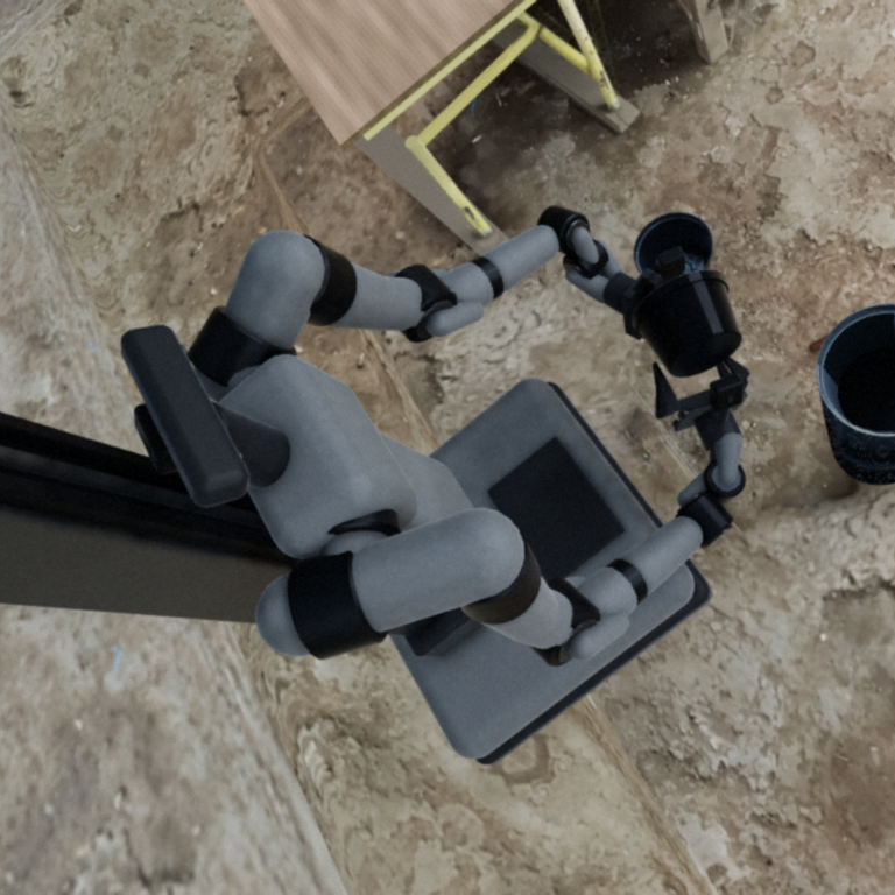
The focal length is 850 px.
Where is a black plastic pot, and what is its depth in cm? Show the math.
Location: (693, 322)
Edge pixels: (649, 345), (731, 304)
Size in pixels = √((731 - 649)² + (345 - 304)²) = 92 px
Actual size ≈ 12.4 cm
Depth = focal length · actual size / size in pixels = 850 · 12.4 / 92 = 114.6 cm
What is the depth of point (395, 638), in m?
1.41
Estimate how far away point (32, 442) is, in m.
0.66
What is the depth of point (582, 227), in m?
1.26
